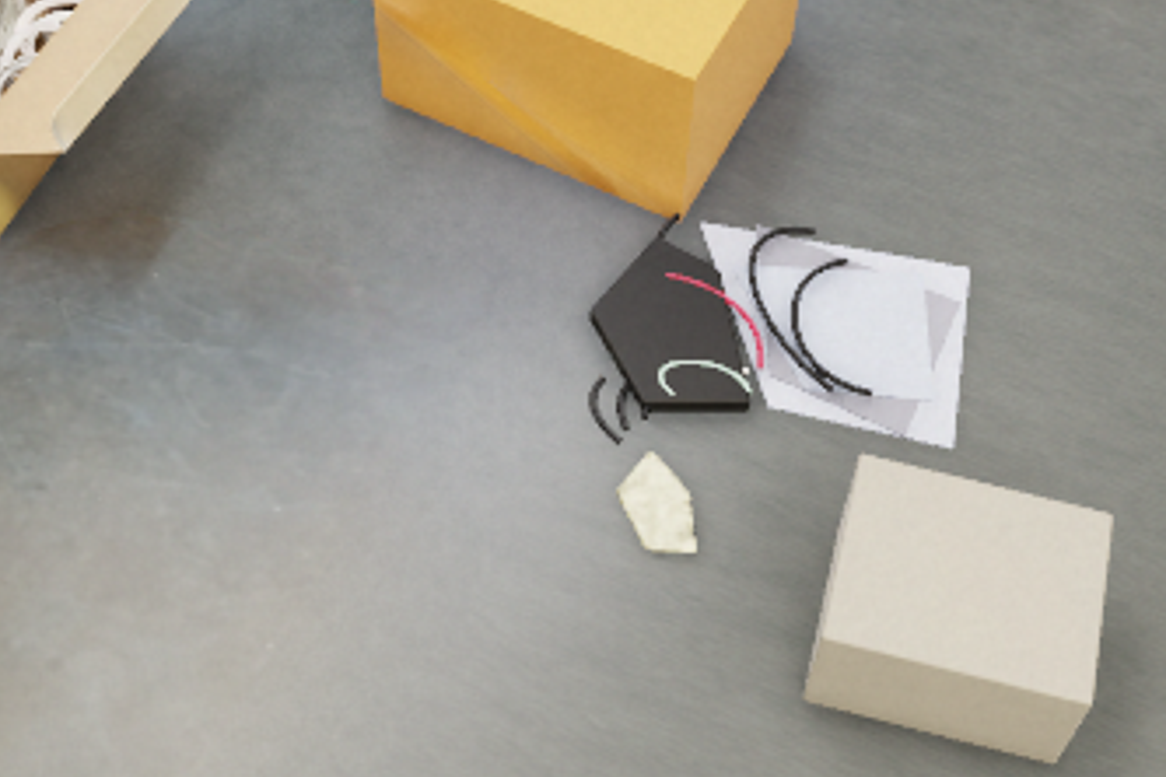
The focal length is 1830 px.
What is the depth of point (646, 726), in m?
1.403
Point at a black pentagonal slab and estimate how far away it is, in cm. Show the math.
Pixel: (649, 327)
Endpoints: (606, 347), (731, 318)
Apparent size = √((731 - 606)² + (347 - 318)²) = 128 px
True size ≈ 11.4 cm
Depth = focal length · true size / apparent size = 1830 · 11.4 / 128 = 163.0 cm
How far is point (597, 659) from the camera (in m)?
1.432
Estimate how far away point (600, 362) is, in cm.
159.8
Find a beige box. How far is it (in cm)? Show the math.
Pixel: (1020, 614)
Endpoints: (830, 577), (1098, 642)
Apparent size = √((1098 - 830)² + (642 - 577)²) = 276 px
True size ≈ 20.1 cm
Depth = focal length · true size / apparent size = 1830 · 20.1 / 276 = 133.3 cm
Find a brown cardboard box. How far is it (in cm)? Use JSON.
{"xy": [68, 85], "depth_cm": 154.1}
